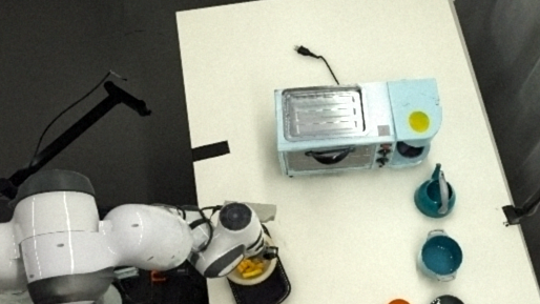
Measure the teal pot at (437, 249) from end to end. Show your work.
Physical size ≈ 13.0 cm
Endpoints: (432, 279), (449, 236)
Size in pixels = sqrt((449 - 432)^2 + (279 - 236)^2) = 46 px
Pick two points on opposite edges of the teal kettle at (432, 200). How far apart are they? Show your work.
Physical size ≈ 12.6 cm
Endpoints: (422, 214), (448, 182)
Size in pixels = sqrt((448 - 422)^2 + (214 - 182)^2) = 41 px
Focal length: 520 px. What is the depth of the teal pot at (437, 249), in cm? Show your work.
Distance from the camera = focal length * physical size / size in pixels = 520 * 13.0 / 46 = 147.0 cm
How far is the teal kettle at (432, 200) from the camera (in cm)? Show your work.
Distance from the camera = focal length * physical size / size in pixels = 520 * 12.6 / 41 = 159.8 cm
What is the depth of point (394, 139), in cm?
138.1
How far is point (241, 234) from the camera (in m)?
1.111
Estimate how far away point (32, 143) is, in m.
2.428
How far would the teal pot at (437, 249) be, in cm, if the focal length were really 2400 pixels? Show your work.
Distance from the camera = focal length * physical size / size in pixels = 2400 * 13.0 / 46 = 678.3 cm
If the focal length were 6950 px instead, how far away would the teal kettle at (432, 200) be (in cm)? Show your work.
Distance from the camera = focal length * physical size / size in pixels = 6950 * 12.6 / 41 = 2135.9 cm
